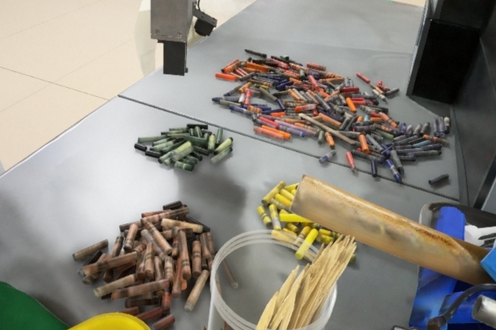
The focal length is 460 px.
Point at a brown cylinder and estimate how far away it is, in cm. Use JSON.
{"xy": [341, 213], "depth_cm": 39.3}
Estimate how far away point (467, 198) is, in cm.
55.8
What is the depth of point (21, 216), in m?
0.497
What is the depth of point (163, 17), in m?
0.535
